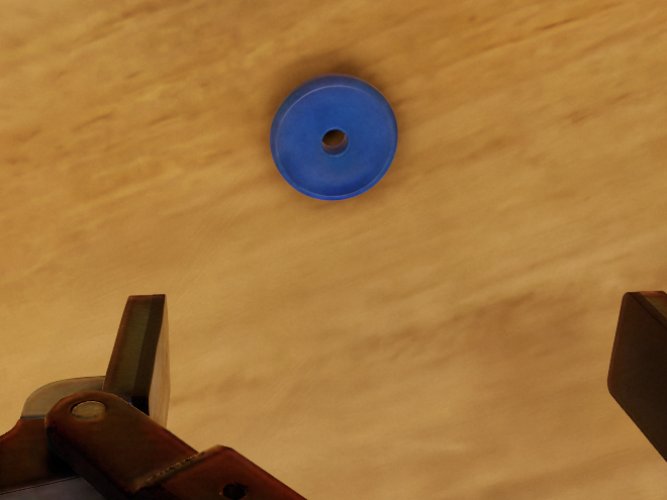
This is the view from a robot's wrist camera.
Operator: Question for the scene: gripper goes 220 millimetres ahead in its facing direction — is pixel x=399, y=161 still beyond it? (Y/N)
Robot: N
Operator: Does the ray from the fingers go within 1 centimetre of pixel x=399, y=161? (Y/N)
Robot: N
